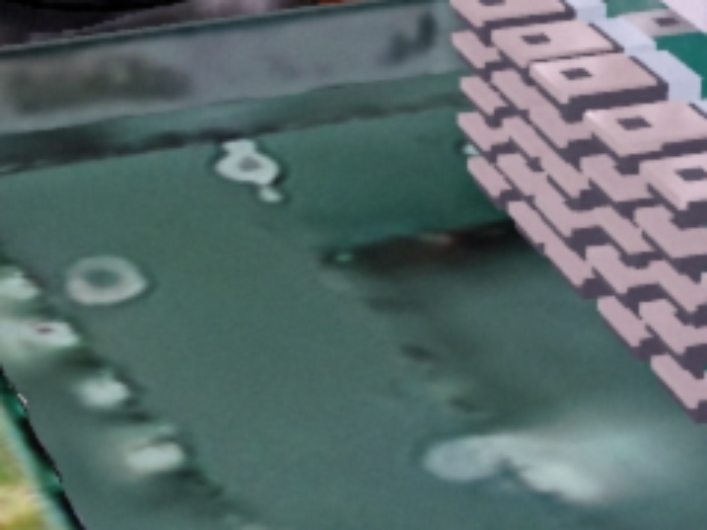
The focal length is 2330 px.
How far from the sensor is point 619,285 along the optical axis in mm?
380

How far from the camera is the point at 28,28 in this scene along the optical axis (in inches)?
28.01

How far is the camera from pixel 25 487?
13.14 inches

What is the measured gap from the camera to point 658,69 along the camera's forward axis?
400 mm

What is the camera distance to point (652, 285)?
0.38 meters

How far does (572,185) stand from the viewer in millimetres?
395
